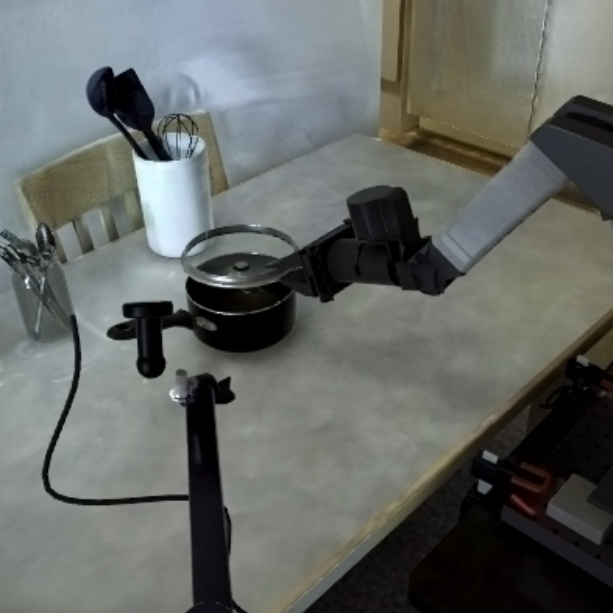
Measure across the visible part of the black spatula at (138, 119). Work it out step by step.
Physical span ≈ 5.2 cm
Opposite edges: (126, 126), (154, 112)
Apparent span = √((154 - 126)² + (126 - 112)²) = 31 px
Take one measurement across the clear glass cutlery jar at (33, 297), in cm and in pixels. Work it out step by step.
Physical span ≈ 7.7 cm
Opposite edges: (15, 303), (68, 287)
Apparent span = √((68 - 15)² + (303 - 287)²) = 55 px
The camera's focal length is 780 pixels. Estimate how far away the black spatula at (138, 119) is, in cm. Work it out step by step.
Depth = focal length · physical span / apparent span = 780 · 5.2 / 31 = 130.8 cm
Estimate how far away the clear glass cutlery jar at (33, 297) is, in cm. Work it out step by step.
Depth = focal length · physical span / apparent span = 780 · 7.7 / 55 = 109.2 cm
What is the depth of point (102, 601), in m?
0.806
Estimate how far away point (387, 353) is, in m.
1.123
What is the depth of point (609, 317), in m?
1.177
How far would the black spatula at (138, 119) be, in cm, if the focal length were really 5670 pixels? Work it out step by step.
Depth = focal length · physical span / apparent span = 5670 · 5.2 / 31 = 951.1 cm
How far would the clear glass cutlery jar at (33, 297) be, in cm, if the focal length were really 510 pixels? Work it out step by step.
Depth = focal length · physical span / apparent span = 510 · 7.7 / 55 = 71.4 cm
